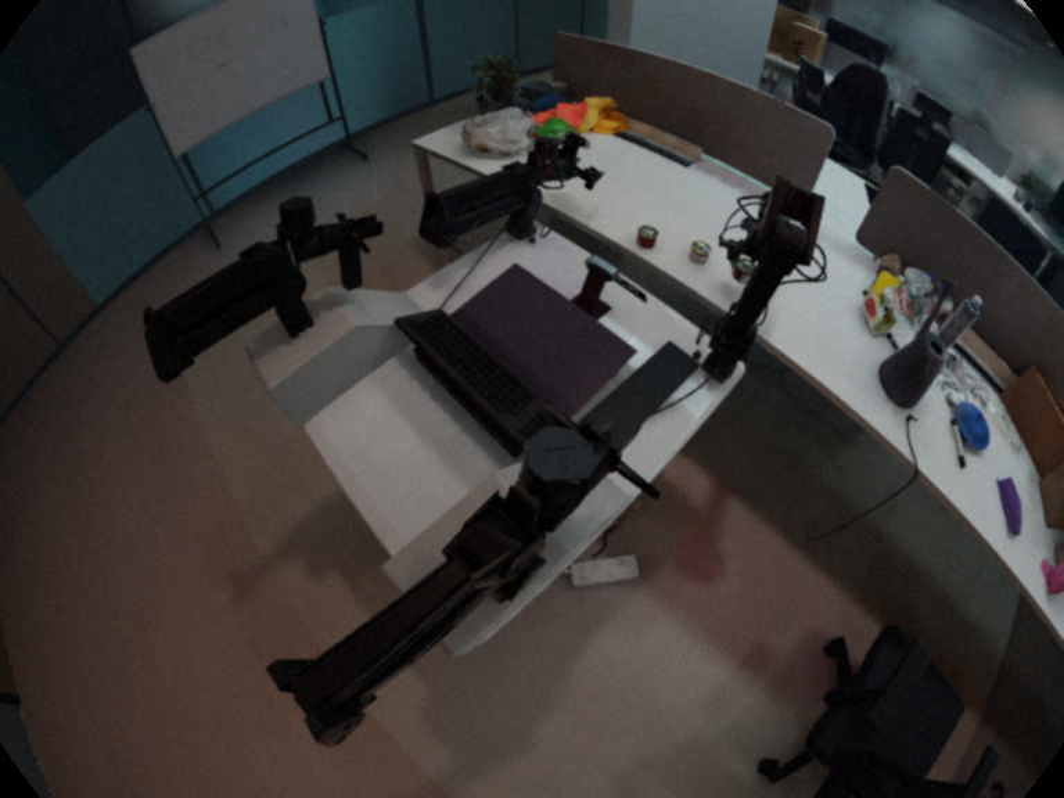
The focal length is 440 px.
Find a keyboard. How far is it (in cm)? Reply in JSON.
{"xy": [486, 385], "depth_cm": 74.5}
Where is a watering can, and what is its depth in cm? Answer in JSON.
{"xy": [920, 356], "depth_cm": 71.2}
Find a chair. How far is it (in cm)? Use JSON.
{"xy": [879, 718], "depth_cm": 55.2}
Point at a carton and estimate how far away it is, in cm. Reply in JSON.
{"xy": [1020, 402], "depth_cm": 72.5}
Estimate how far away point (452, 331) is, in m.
0.829
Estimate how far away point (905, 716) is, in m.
0.659
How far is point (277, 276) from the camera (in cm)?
64.2
